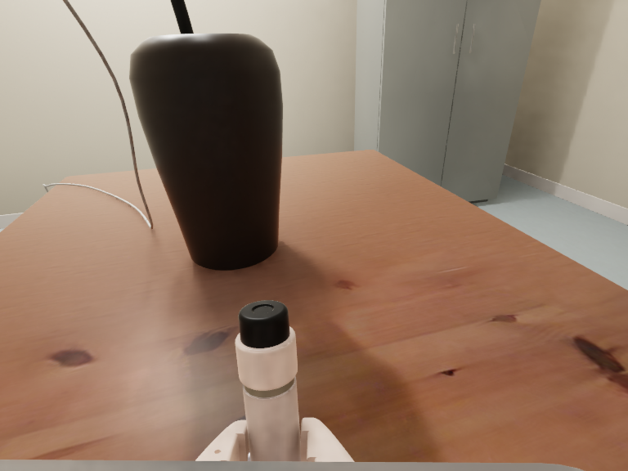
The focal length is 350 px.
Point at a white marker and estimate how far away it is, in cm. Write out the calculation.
Position in the image: (261, 377)
Edge pixels: (242, 383), (295, 379)
Size in pixels = sqrt((295 - 242)^2 + (383 - 379)^2) = 53 px
True size: about 1.5 cm
Distance = focal length * true size / size in pixels = 350 * 1.5 / 53 = 9.9 cm
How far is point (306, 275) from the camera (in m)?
0.421
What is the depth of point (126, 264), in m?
0.459
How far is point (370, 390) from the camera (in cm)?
27.6
